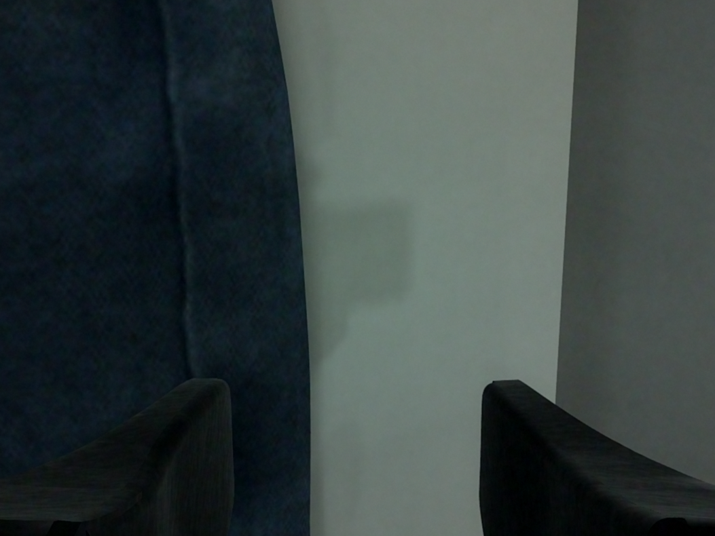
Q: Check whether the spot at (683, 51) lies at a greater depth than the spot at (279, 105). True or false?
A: True.
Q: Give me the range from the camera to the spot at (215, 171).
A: 14.8cm.
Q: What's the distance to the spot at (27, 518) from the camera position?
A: 6.9cm.
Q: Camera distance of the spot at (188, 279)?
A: 15.0cm.
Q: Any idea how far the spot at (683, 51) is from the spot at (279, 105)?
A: 14.3cm.
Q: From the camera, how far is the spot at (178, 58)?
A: 13.8cm.
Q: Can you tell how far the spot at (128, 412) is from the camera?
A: 14.8cm.
